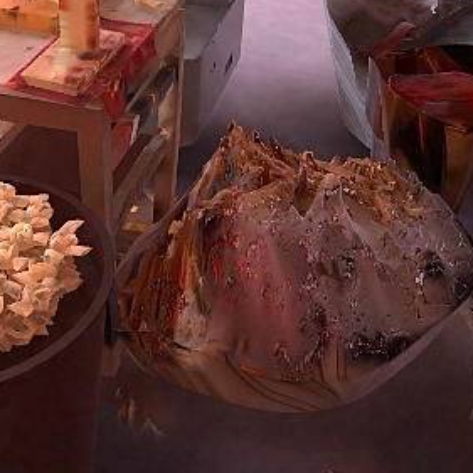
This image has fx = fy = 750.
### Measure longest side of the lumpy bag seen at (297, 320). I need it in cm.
49.1 centimeters

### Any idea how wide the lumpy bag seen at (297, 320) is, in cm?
30.3 centimeters

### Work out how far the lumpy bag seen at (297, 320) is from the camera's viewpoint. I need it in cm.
100.0 centimeters

